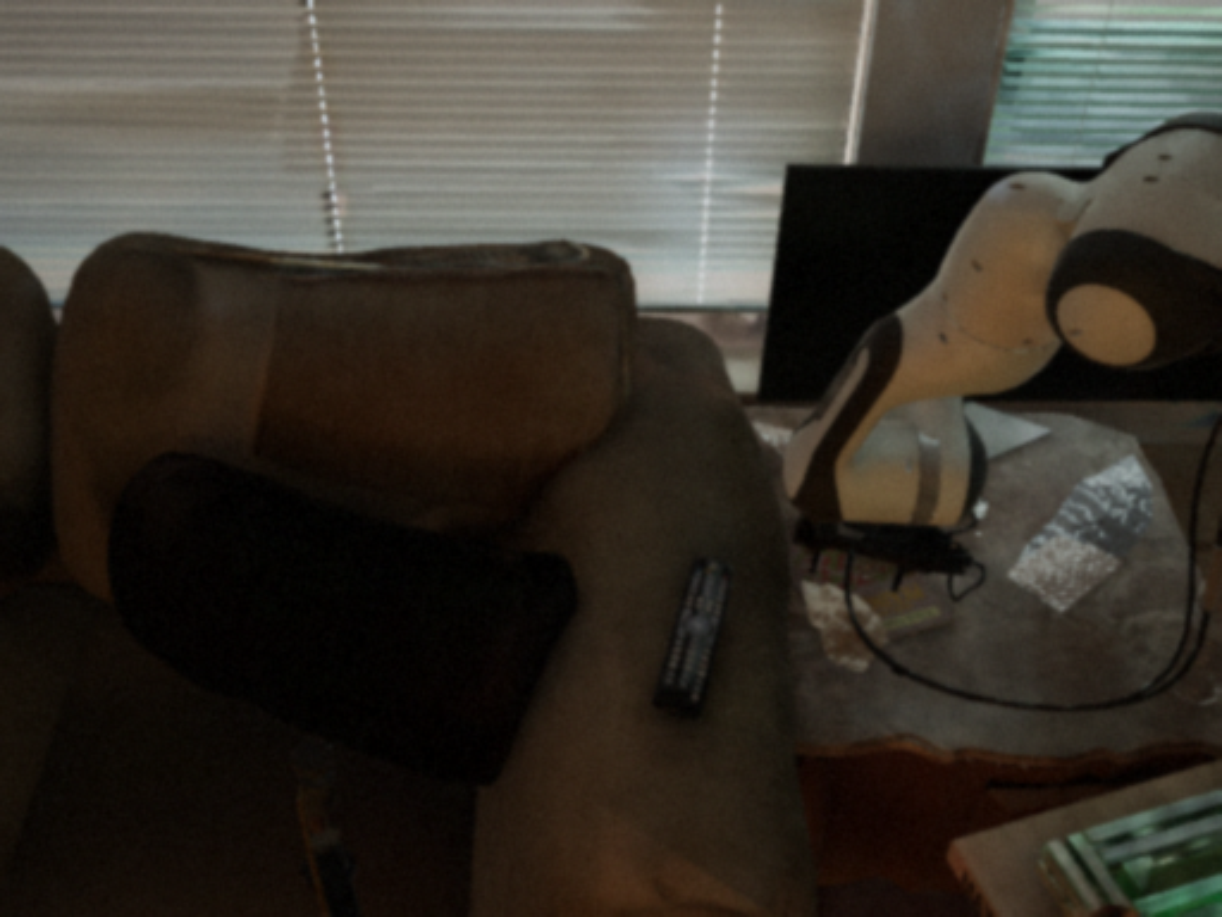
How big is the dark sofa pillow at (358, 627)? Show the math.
True span ≈ 49.3 cm
Edge pixels: (107, 558), (539, 677)
Span in the image = √((539 - 107)² + (677 - 558)²) = 448 px
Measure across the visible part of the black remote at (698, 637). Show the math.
True span ≈ 4.8 cm
Edge pixels: (671, 630), (718, 643)
Span in the image = √((718 - 671)² + (643 - 630)²) = 49 px
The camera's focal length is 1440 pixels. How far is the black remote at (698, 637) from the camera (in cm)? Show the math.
Distance from the camera = focal length × true span / span in the image = 1440 × 4.8 / 49 = 141.1 cm
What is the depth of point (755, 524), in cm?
163.6
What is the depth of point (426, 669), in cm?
143.6
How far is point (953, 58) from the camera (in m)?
1.827
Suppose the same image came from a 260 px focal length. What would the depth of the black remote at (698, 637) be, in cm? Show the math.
Distance from the camera = focal length × true span / span in the image = 260 × 4.8 / 49 = 25.5 cm
